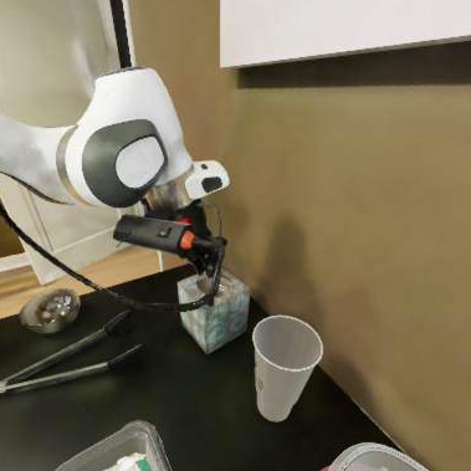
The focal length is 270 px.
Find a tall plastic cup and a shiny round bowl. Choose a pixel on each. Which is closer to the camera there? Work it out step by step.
Tall plastic cup: at (288, 337), depth ≈ 43.8 cm
Shiny round bowl: at (41, 305), depth ≈ 64.9 cm
Depths: 43.8 < 64.9
Answer: tall plastic cup
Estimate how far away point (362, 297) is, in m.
0.41
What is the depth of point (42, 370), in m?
0.54
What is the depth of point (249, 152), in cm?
57.2
